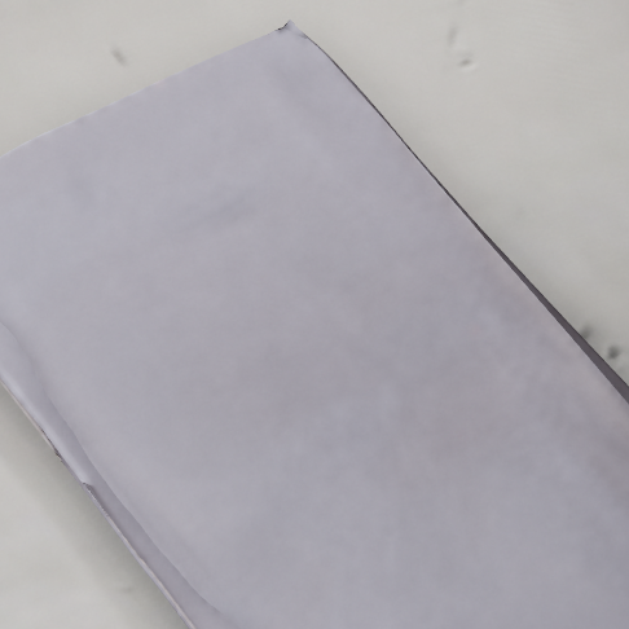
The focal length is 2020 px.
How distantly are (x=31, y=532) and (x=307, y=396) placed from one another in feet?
0.156

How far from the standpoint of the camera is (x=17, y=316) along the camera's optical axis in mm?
322

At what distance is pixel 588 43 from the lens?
37.3cm

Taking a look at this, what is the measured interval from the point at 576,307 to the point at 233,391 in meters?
0.064

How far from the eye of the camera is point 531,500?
27.6cm

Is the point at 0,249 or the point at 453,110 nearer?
the point at 0,249

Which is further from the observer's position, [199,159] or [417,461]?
[199,159]

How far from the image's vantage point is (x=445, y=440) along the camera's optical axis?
288 millimetres

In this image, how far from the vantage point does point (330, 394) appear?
29.6 cm

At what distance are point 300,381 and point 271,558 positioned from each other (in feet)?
0.092

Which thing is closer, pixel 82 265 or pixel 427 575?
pixel 427 575

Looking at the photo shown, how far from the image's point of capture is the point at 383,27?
0.381m

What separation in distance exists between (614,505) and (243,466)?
2.13 inches

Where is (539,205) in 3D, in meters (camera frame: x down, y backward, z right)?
(-0.019, -0.346, 0.038)

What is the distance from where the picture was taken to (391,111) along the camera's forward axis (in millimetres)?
364

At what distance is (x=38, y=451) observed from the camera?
31.7 cm

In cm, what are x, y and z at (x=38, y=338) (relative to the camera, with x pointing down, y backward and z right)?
(0.4, -31.8, -4.3)

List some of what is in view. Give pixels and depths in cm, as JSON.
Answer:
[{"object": "grey pouch", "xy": [324, 357], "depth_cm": 30.2}]
